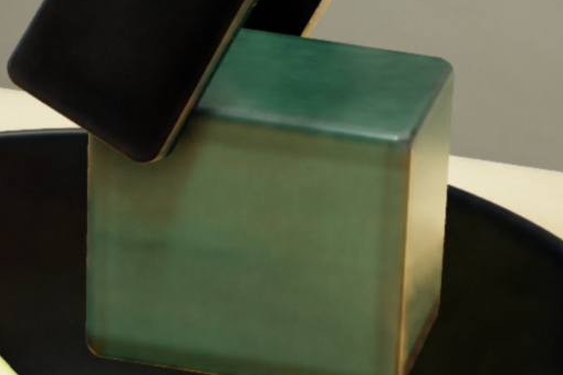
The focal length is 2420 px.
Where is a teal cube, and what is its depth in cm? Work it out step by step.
Location: (256, 273)
Edge pixels: (87, 181), (444, 234)
Span in pixels = sqrt((444 - 87)^2 + (234 - 181)^2) = 361 px
True span: about 4.7 cm
Depth = focal length * true span / span in pixels = 2420 * 4.7 / 361 = 31.5 cm
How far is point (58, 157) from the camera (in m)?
0.425
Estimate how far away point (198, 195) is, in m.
0.296
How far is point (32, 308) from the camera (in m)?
0.428
